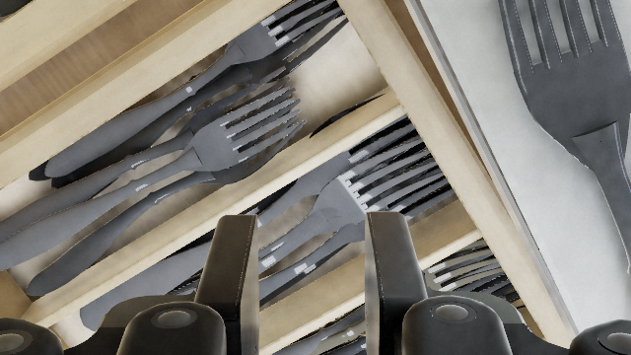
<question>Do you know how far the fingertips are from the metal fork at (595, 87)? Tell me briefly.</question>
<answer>About 7.1 cm straight-line.</answer>
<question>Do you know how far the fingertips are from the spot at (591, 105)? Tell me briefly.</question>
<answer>About 6.8 cm straight-line.</answer>
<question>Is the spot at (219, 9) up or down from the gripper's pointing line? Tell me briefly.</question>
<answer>Shift up.</answer>
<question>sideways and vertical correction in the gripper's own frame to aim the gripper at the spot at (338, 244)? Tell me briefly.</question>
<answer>Shift 1.1 cm to the right and 8.7 cm down.</answer>
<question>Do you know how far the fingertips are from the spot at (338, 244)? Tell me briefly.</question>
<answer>About 22.8 cm straight-line.</answer>
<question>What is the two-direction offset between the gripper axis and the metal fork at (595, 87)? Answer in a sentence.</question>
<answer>The gripper should go 5.8 cm to the right and 2.6 cm up.</answer>
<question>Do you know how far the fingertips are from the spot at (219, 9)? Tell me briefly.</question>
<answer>About 18.2 cm straight-line.</answer>
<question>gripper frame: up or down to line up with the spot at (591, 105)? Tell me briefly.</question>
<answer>You'd move up.</answer>
